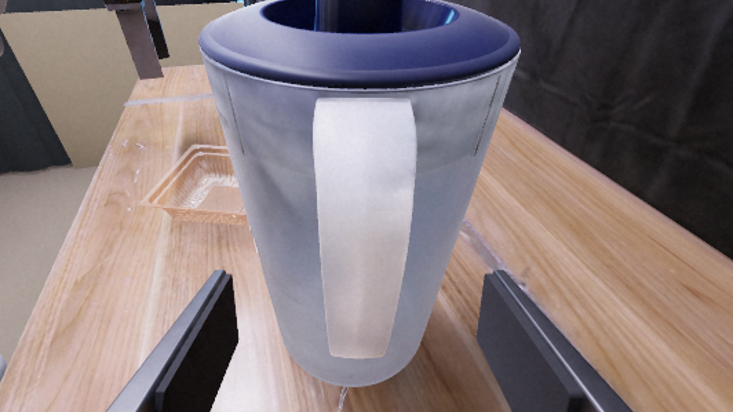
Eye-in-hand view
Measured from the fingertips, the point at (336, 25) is 13 centimetres away.
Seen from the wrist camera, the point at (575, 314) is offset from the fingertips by 22 centimetres to the right.
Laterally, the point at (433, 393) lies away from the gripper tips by 7 centimetres to the right.
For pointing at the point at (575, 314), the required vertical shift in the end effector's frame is down.
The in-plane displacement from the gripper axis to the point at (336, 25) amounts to 1 centimetre to the left and 10 centimetres up.
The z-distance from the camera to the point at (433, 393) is 30 centimetres.
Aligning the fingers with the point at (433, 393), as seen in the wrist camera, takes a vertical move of 17 centimetres down.
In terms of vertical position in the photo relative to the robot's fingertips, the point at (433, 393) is further down.
